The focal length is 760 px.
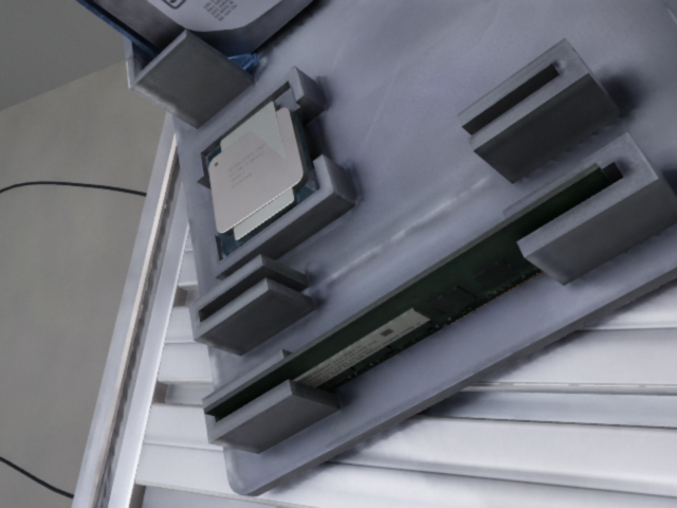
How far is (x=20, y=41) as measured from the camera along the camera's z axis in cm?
180.6

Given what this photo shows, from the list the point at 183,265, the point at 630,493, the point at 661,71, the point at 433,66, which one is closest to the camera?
the point at 630,493

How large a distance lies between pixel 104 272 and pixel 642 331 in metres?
1.480

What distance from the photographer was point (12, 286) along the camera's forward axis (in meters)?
1.785

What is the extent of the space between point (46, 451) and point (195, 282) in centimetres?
132.7

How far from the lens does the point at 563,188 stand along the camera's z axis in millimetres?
177

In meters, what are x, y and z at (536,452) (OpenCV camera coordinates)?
(0.052, 0.052, 0.200)

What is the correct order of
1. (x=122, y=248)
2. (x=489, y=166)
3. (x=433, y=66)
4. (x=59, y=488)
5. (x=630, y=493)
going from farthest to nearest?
(x=122, y=248) > (x=59, y=488) > (x=433, y=66) > (x=489, y=166) > (x=630, y=493)

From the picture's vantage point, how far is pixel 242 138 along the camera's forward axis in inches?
11.39

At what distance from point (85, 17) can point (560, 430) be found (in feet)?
5.574

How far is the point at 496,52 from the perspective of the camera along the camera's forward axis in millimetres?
244

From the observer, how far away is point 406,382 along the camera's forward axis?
21.9 cm

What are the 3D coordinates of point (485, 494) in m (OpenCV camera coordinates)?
(0.039, 0.065, 0.205)

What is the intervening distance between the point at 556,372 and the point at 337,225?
0.294 feet

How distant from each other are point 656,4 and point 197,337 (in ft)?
0.558

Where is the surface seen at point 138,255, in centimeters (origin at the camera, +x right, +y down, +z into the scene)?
(-9.2, 0.1, 34.3)

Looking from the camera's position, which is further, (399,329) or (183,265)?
(183,265)

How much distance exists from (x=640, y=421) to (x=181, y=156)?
0.716ft

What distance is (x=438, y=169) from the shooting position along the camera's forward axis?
0.241 m

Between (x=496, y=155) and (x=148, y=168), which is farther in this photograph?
(x=148, y=168)

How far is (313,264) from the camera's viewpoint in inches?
10.19

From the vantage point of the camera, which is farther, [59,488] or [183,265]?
[59,488]

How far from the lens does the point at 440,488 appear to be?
8.40 inches
